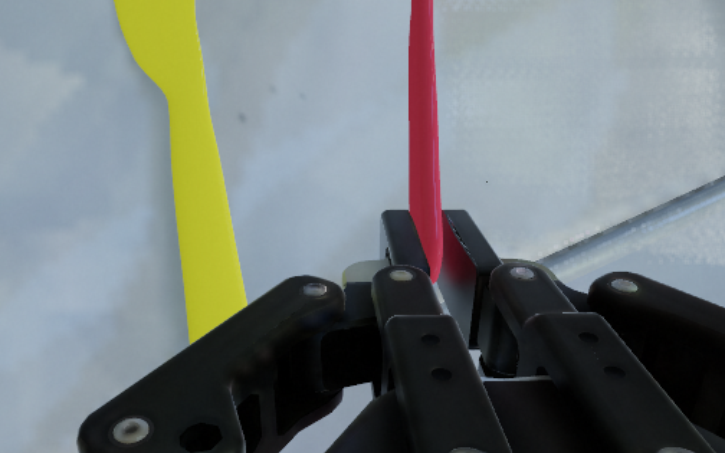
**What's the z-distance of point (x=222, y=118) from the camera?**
About 197mm from the camera.

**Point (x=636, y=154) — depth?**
262mm.

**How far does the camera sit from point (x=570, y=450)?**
Estimated at 86mm.

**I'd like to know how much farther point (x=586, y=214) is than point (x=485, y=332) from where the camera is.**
Approximately 122mm.

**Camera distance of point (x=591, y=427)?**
I'd say 86mm.

